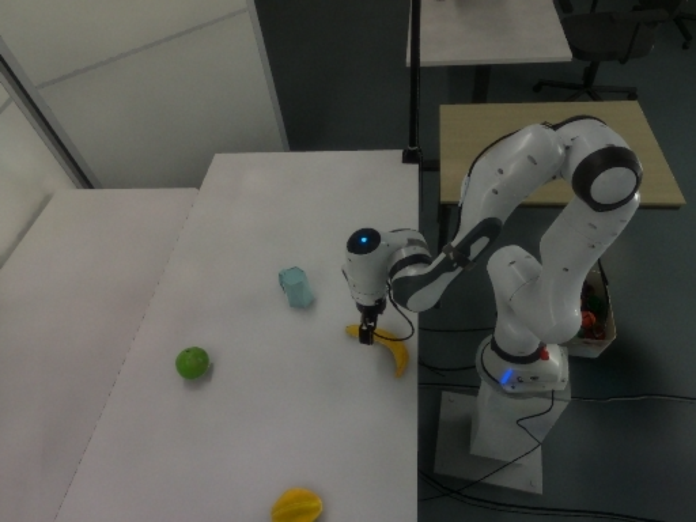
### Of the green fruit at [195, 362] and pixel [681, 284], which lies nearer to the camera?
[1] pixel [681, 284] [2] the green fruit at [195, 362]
2

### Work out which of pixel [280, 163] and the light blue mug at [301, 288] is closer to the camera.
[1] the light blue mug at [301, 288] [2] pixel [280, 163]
1

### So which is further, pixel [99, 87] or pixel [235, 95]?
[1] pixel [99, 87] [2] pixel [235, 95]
2

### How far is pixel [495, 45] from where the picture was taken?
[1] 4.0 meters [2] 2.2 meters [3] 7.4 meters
2

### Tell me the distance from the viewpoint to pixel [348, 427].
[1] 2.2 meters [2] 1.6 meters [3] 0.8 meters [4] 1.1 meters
4

